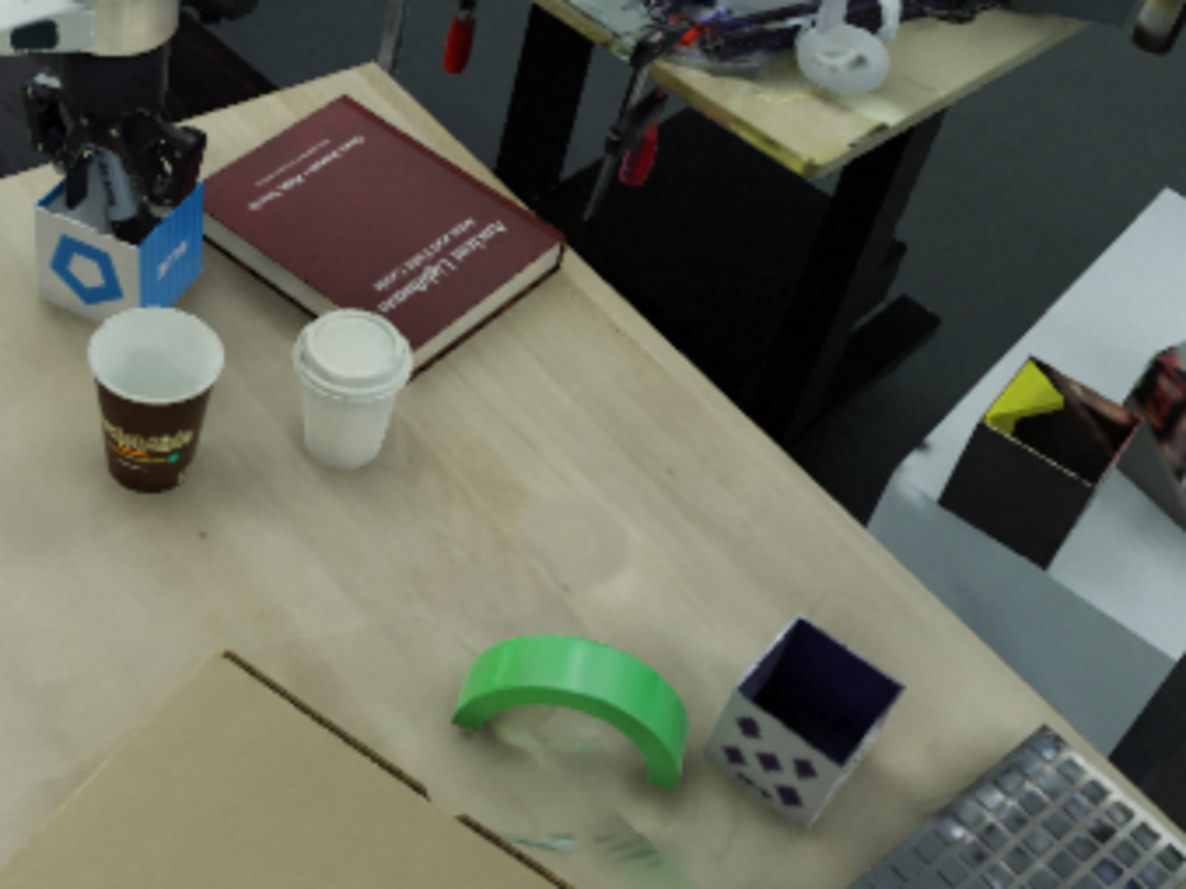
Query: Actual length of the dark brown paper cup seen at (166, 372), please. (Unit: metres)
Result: Roughly 0.13 metres at its longest.
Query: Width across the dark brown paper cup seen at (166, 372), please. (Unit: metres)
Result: Maybe 0.07 metres.
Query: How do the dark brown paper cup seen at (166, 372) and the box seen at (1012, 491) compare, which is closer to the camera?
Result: I'd say the dark brown paper cup.
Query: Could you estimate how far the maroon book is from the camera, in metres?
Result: The depth is 1.41 metres.
